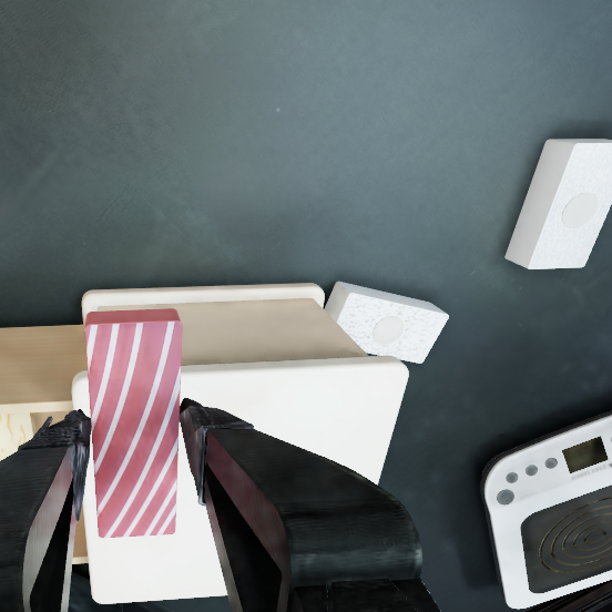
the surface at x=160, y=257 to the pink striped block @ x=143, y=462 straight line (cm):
18.2
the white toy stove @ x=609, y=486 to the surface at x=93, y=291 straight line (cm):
41.5
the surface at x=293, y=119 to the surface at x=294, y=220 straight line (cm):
5.5
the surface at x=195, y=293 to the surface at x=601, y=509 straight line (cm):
37.4
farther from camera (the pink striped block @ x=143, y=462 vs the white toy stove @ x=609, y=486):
white toy stove
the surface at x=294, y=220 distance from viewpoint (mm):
317
